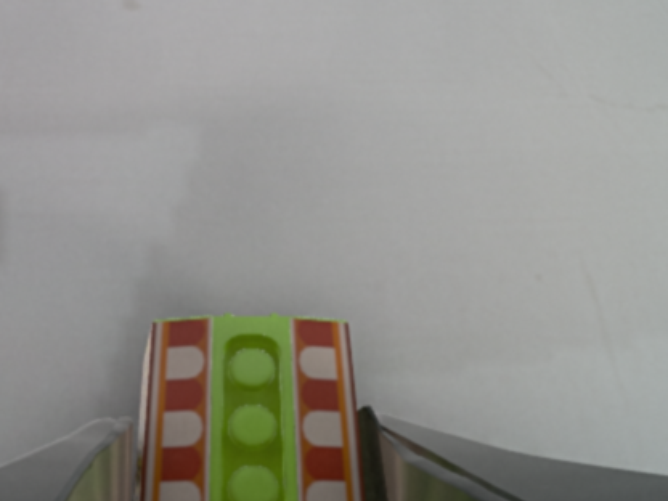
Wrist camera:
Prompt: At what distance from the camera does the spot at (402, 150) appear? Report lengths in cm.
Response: 15.6

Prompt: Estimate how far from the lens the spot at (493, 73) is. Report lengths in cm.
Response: 17.3

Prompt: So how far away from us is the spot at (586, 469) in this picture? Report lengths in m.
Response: 0.055

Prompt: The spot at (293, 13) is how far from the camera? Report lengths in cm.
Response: 17.9

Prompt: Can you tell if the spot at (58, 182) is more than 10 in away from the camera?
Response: No

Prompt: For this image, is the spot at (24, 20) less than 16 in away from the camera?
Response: Yes

